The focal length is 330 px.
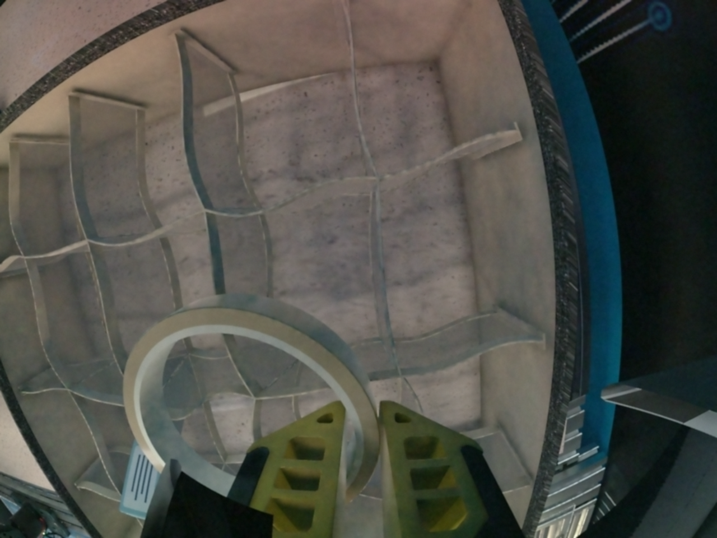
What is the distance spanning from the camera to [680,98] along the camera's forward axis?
10.1 centimetres

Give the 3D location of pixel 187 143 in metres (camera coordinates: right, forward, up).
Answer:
(-0.065, 0.108, 0.048)

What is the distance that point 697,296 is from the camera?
125mm

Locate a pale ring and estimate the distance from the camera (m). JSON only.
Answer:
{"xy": [233, 311], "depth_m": 0.087}

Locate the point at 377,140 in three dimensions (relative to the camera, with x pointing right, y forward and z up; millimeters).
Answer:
(12, 186, 76)

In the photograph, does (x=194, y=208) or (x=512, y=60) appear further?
(x=194, y=208)

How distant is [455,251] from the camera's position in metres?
0.197

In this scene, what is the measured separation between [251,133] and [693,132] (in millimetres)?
264

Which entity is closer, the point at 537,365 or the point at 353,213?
the point at 537,365

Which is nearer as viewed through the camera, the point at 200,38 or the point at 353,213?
the point at 200,38

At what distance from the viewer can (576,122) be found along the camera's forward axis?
209 mm

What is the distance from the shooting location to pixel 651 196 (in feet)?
0.500

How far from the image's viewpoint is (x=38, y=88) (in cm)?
8.1

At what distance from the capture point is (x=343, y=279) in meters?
0.200

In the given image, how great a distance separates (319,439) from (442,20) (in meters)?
0.182

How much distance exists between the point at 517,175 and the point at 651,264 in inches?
6.09

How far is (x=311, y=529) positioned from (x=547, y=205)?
4.65 inches

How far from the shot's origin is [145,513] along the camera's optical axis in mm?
122
